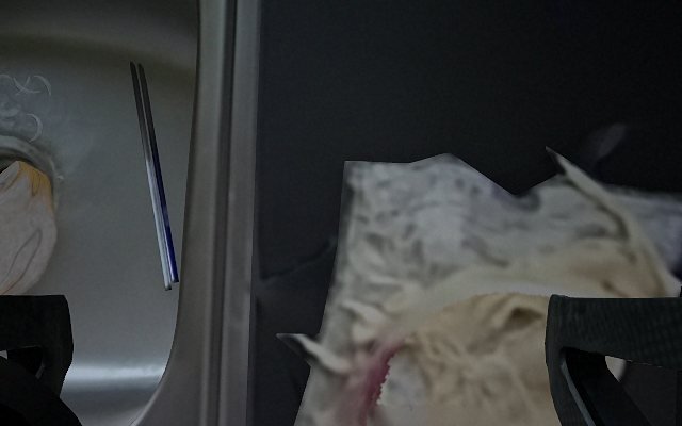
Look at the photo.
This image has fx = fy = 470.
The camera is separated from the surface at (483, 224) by 8.4 in.
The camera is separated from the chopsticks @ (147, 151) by 16.8 in.
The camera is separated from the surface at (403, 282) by 8.2 in.
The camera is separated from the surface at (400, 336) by 8.0 in.
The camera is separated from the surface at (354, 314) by 8.2 in.
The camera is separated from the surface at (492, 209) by 8.5 in.
